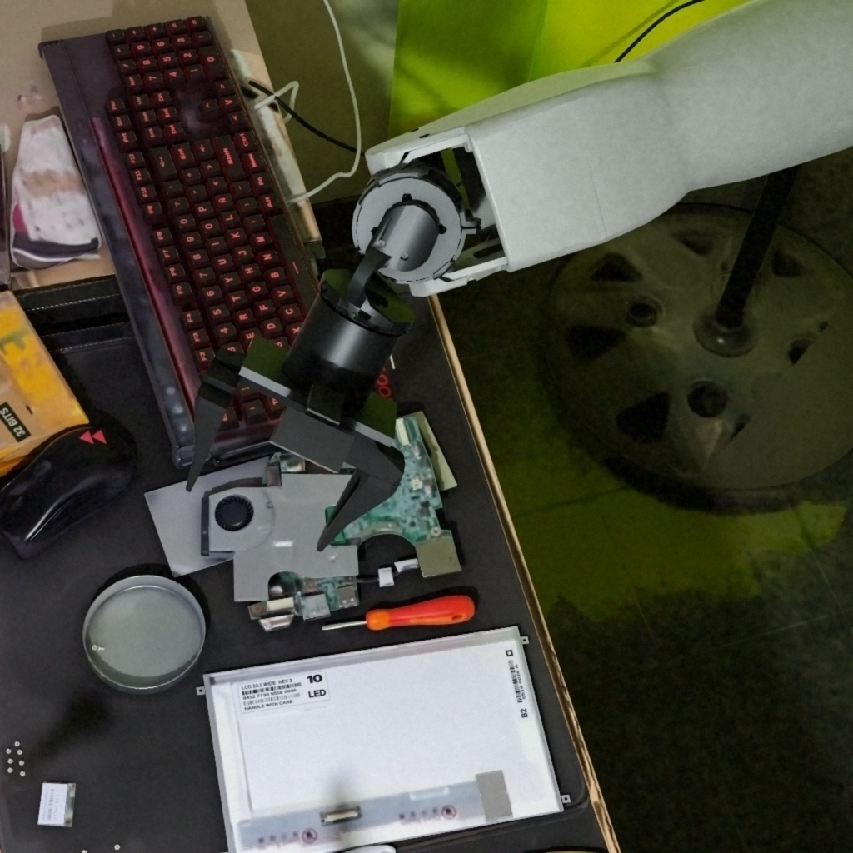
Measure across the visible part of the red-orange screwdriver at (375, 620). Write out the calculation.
Real size ≈ 11.4 cm
Edge pixels: (322, 628), (474, 606)
Size in the image = √((474 - 322)² + (628 - 606)²) = 154 px
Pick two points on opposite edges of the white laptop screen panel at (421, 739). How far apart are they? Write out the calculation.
Real size ≈ 23.6 cm
Edge pixels: (216, 771), (541, 721)
Size in the image = √((541 - 216)² + (771 - 721)²) = 329 px
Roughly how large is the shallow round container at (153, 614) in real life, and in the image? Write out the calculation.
Real size ≈ 8.9 cm
Edge pixels: (82, 634), (204, 634)
Size in the image = 204 - 82 = 122 px
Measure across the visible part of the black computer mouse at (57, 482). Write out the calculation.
Real size ≈ 6.2 cm
Edge pixels: (38, 454), (84, 521)
Size in the image = √((84 - 38)² + (521 - 454)²) = 81 px
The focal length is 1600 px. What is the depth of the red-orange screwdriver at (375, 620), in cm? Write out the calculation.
Distance from the camera = focal length · real size / size in the image = 1600 · 11.4 / 154 = 118.4 cm
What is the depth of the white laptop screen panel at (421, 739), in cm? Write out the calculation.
Distance from the camera = focal length · real size / size in the image = 1600 · 23.6 / 329 = 114.8 cm
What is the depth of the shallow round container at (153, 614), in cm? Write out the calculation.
Distance from the camera = focal length · real size / size in the image = 1600 · 8.9 / 122 = 116.7 cm
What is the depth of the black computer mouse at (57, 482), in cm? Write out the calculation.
Distance from the camera = focal length · real size / size in the image = 1600 · 6.2 / 81 = 122.5 cm
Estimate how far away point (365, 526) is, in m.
1.229
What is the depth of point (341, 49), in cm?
162.1
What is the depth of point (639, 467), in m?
2.146
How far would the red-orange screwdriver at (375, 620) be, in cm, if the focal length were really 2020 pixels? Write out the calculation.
Distance from the camera = focal length · real size / size in the image = 2020 · 11.4 / 154 = 149.5 cm
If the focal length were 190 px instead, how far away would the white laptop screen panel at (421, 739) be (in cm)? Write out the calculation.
Distance from the camera = focal length · real size / size in the image = 190 · 23.6 / 329 = 13.6 cm
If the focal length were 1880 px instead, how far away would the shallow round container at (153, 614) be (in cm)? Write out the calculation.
Distance from the camera = focal length · real size / size in the image = 1880 · 8.9 / 122 = 137.1 cm
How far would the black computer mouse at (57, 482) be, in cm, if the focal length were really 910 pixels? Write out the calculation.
Distance from the camera = focal length · real size / size in the image = 910 · 6.2 / 81 = 69.7 cm
